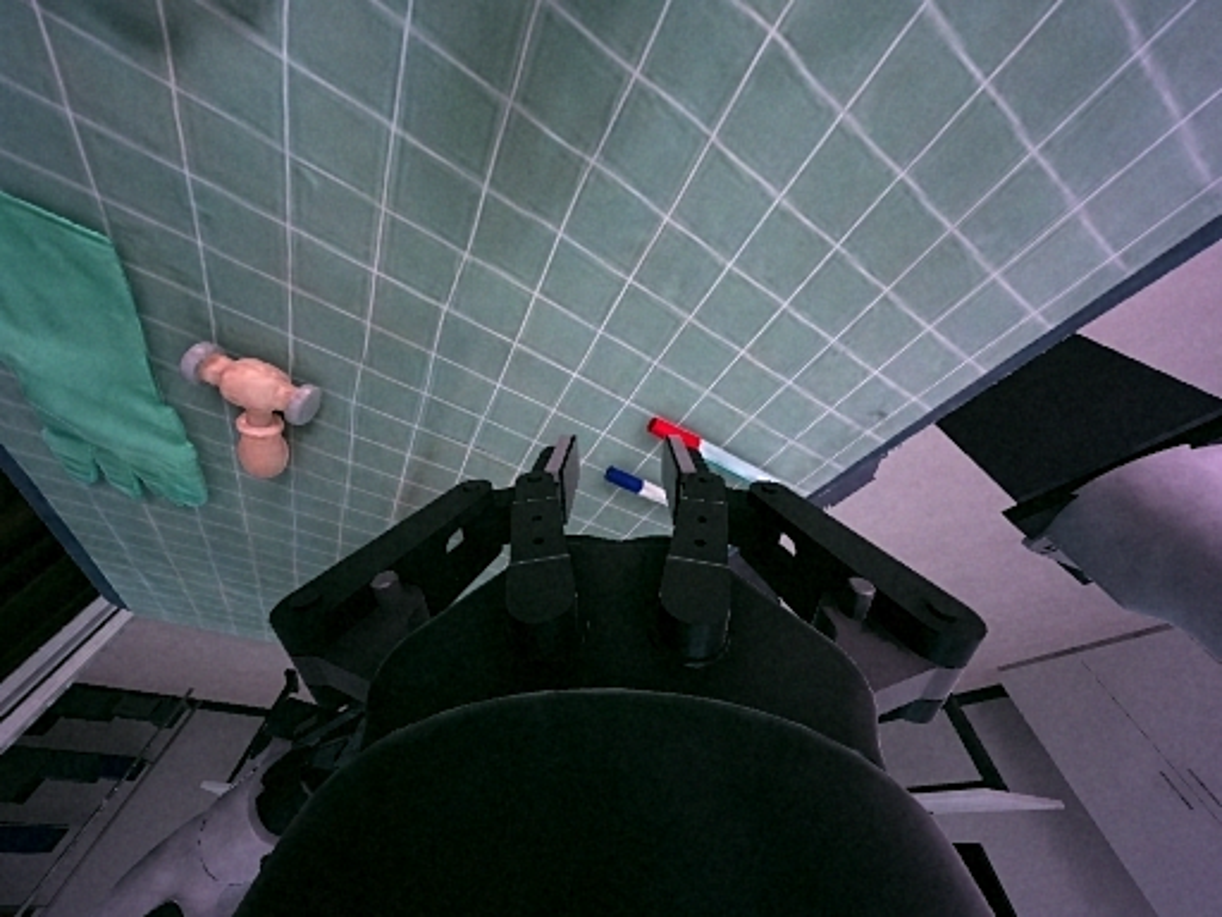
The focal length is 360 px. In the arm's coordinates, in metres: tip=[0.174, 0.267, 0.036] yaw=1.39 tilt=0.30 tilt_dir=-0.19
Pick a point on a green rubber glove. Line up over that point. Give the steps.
Green rubber glove: at (91, 385)
Going straight down, the gripper lands at: (622, 333)
Error right in the image ≈ -0.408 m
Error up in the image ≈ -0.035 m
Image right, in the arm's axes = (cos(yaw), sin(yaw)) = (cos(1.39), sin(1.39)) = (0.180, 0.984)
Image up, in the arm's axes = (-sin(yaw), cos(yaw)) = (-0.984, 0.180)
Move = error right * image right + error up * image up = -0.408 * (0.180, 0.984) + (-0.035) * (-0.984, 0.180) = (-0.039, -0.408) m
Goal = tip + move = (0.174, 0.267) + (-0.039, -0.408) = (0.135, -0.141) m
Distance to move = sqrt((-0.039)^2 + (-0.408)^2) = 0.410 m
Already lined up (within 0.02 m)? 0.410 >= 0.02, so no
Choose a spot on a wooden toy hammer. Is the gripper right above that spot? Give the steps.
Wooden toy hammer: at (201, 364)
Going straight down, the gripper lands at: (622, 333)
Error right in the image ≈ -0.290 m
Error up in the image ≈ -0.010 m
Image right, in the arm's axes = (cos(yaw), sin(yaw)) = (cos(1.39), sin(1.39)) = (0.180, 0.984)
Image up, in the arm's axes = (-sin(yaw), cos(yaw)) = (-0.984, 0.180)
Move = error right * image right + error up * image up = -0.290 * (0.180, 0.984) + (-0.010) * (-0.984, 0.180) = (-0.042, -0.287) m
Goal = tip + move = (0.174, 0.267) + (-0.042, -0.287) = (0.132, -0.020) m
Distance to move = sqrt((-0.042)^2 + (-0.287)^2) = 0.290 m
Lined up (within 0.02 m)? 0.290 >= 0.02, so no
